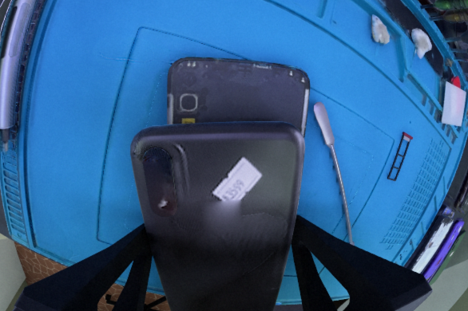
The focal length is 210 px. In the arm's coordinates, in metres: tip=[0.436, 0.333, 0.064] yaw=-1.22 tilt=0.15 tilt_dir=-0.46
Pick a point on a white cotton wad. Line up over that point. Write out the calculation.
White cotton wad: at (417, 34)
Going straight down, the gripper lands at: (219, 217)
Offset right in the picture ≈ 0.149 m
Offset up in the picture ≈ 0.124 m
Picture right, in the arm's axes = (cos(yaw), sin(yaw)) = (cos(-1.22), sin(-1.22)) = (0.344, -0.939)
Picture up, in the arm's axes = (-sin(yaw), cos(yaw)) = (0.939, 0.344)
Move = offset right · picture right + offset up · picture up = 0.149 · (0.344, -0.939) + 0.124 · (0.939, 0.344) = (0.168, -0.097) m
New position = tip + move = (0.436, 0.333) + (0.168, -0.097) = (0.604, 0.236) m
Length of the move = √(0.168² + (-0.097)²) = 0.194 m
Lined up already (within 0.02 m)? 0.194 ≥ 0.02, so no
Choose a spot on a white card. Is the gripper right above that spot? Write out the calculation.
White card: at (447, 116)
Going straight down, the gripper lands at: (219, 217)
Offset right in the picture ≈ 0.227 m
Offset up in the picture ≈ 0.066 m
Picture right, in the arm's axes = (cos(yaw), sin(yaw)) = (cos(-1.22), sin(-1.22)) = (0.344, -0.939)
Picture up, in the arm's axes = (-sin(yaw), cos(yaw)) = (0.939, 0.344)
Move = offset right · picture right + offset up · picture up = 0.227 · (0.344, -0.939) + 0.066 · (0.939, 0.344) = (0.140, -0.190) m
New position = tip + move = (0.436, 0.333) + (0.140, -0.190) = (0.576, 0.143) m
Length of the move = √(0.140² + (-0.190)²) = 0.236 m
Lined up (within 0.02 m)? 0.236 ≥ 0.02, so no
